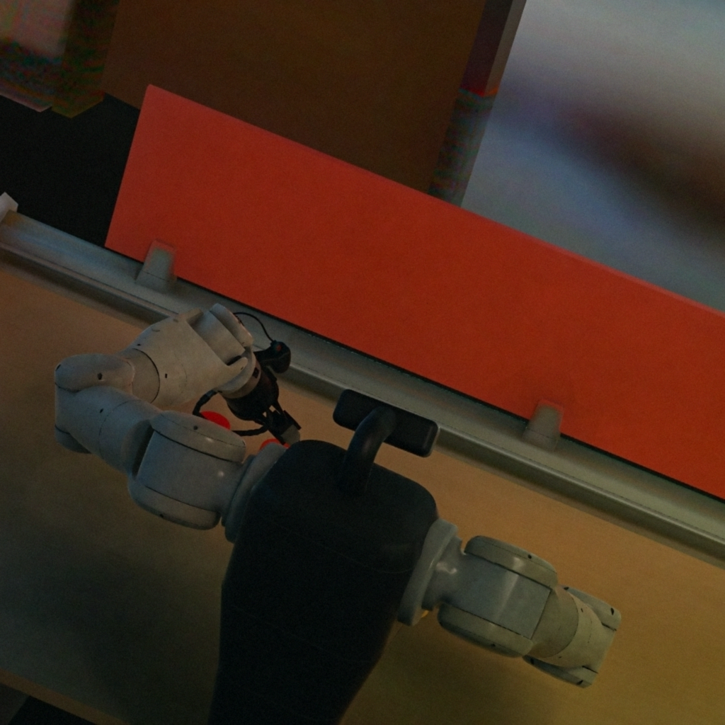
Q1. Determine whether point (398,221) is positioned at a distance of less than 2 m from the camera.
A1. no

Q2. Determine whether point (155,373) is positioned at a distance of less than 8.2 m from the camera.
A2. yes

Q3. Determine whether point (460,709) is positioned at a distance of less than 2 m from the camera.
A3. no

